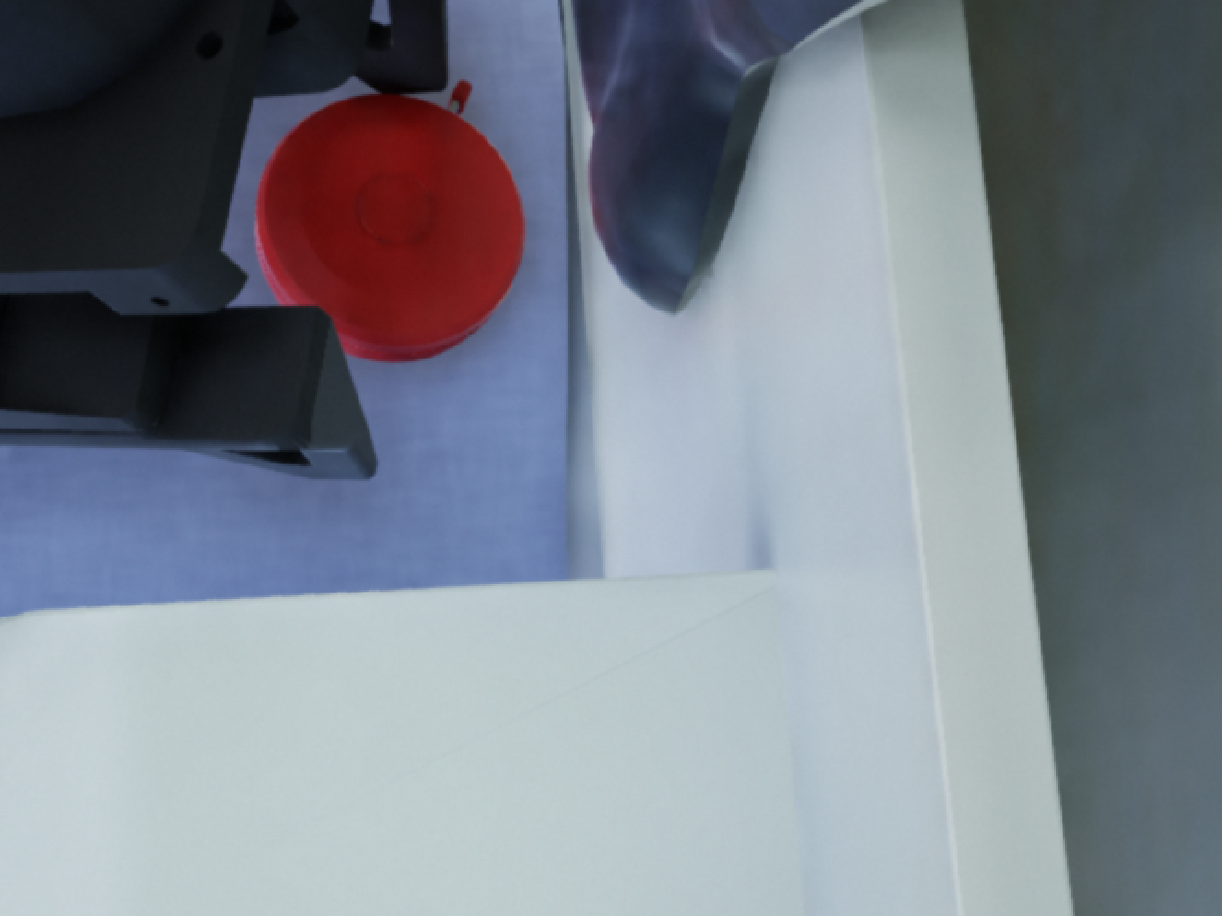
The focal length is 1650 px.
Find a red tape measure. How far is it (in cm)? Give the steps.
Pixel: (391, 216)
Opposite edges: (369, 94), (410, 361)
Span in pixels = √((410 - 369)² + (361 - 94)²) = 270 px
True span ≈ 5.2 cm
Depth = focal length × true span / span in pixels = 1650 × 5.2 / 270 = 31.8 cm
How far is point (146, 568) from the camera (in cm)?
31.2
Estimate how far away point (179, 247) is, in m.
0.202
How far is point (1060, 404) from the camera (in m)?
0.315
